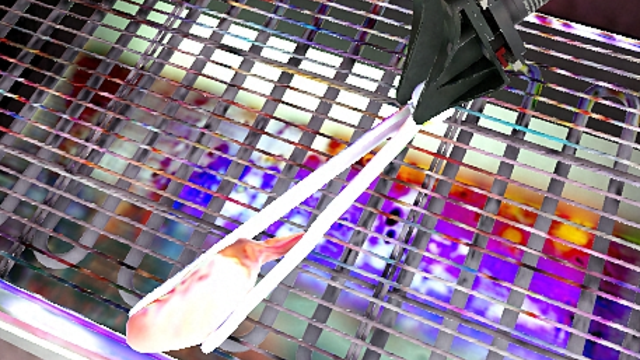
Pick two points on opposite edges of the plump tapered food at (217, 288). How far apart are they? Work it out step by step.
Physical span: about 13.7 cm
Edge pixels: (138, 351), (286, 235)
Span in pixels = sqrt((286 - 138)^2 + (351 - 235)^2) = 188 px
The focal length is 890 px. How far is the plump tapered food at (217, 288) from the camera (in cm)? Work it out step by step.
Depth = focal length * physical span / span in pixels = 890 * 13.7 / 188 = 64.9 cm
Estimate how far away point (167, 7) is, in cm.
109.9
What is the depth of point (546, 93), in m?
0.901
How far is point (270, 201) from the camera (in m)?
0.753
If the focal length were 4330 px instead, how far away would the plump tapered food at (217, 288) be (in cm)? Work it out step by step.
Depth = focal length * physical span / span in pixels = 4330 * 13.7 / 188 = 315.5 cm
